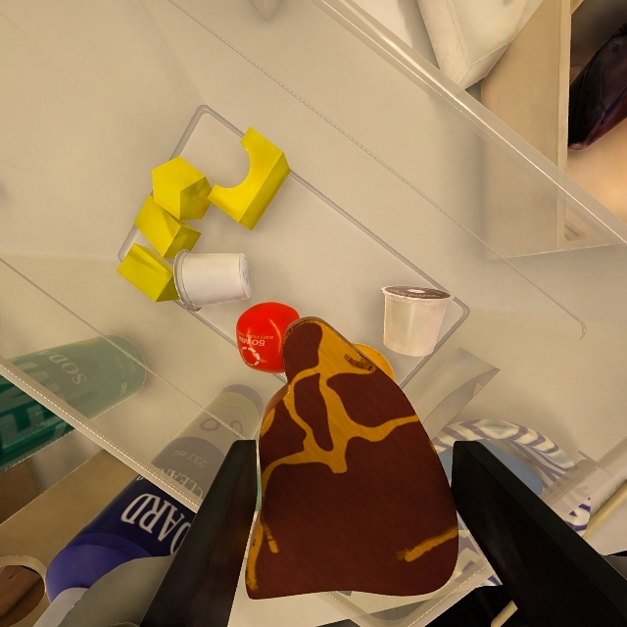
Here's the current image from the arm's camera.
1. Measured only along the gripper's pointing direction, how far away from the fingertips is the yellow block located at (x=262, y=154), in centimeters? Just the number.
10.5
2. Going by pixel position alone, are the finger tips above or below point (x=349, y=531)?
above
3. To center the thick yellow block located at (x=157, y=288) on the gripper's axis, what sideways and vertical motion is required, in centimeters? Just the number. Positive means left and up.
(13.7, 5.3)
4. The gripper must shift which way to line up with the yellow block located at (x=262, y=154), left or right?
left
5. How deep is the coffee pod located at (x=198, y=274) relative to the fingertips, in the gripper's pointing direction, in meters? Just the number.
0.100
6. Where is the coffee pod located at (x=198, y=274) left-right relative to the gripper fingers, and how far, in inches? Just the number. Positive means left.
3.8
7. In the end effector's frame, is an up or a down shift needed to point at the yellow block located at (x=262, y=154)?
up
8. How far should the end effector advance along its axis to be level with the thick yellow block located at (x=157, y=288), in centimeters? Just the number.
11.4
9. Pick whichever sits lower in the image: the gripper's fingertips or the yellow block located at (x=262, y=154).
the gripper's fingertips
